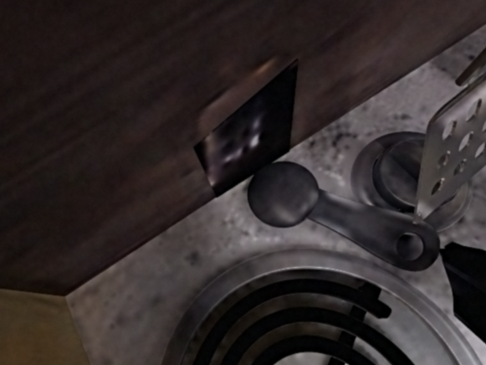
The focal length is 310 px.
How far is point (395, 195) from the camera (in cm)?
14.2
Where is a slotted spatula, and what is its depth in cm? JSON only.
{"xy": [462, 127], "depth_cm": 7.1}
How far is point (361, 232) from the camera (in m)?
0.14
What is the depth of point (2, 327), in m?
0.11
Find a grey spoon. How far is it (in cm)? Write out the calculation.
Pixel: (268, 200)
Endpoints: (249, 183), (439, 246)
Size in the image = √((439 − 249)² + (246 − 183)²) = 200 px
True size ≈ 9.0 cm
Depth = focal length × true size / size in the image = 310 × 9.0 / 200 = 13.9 cm
